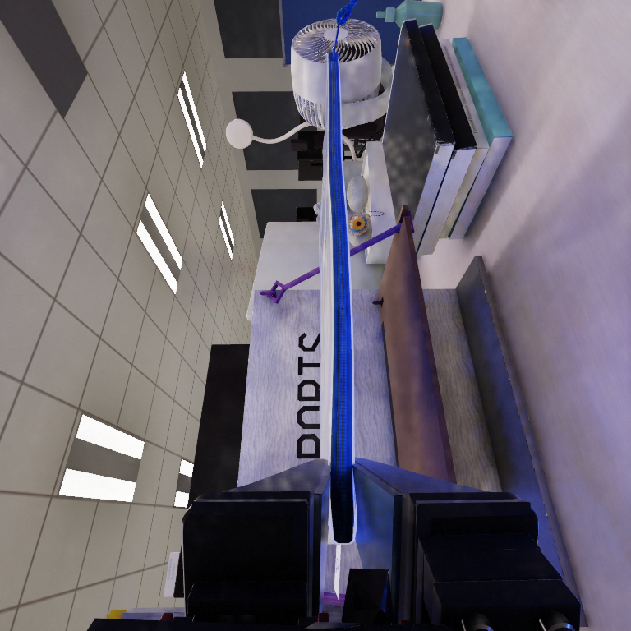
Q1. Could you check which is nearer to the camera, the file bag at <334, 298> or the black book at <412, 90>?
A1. file bag

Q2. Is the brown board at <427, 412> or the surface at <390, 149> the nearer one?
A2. brown board at <427, 412>

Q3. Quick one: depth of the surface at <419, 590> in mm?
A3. 75

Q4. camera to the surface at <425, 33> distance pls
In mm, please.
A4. 553

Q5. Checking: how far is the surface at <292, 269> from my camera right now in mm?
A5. 1028

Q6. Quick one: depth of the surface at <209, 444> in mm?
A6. 851

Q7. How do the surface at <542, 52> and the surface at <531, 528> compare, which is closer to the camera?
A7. surface at <531, 528>

